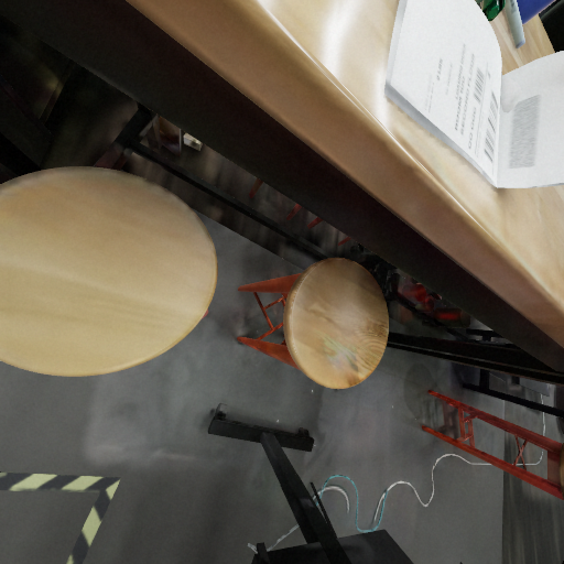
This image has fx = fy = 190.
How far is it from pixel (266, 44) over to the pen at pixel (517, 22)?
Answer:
around 427 millimeters
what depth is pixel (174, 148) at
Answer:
around 945 millimeters
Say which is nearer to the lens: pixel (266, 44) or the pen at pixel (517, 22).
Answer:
pixel (266, 44)
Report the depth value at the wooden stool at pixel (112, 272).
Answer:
around 297 millimeters
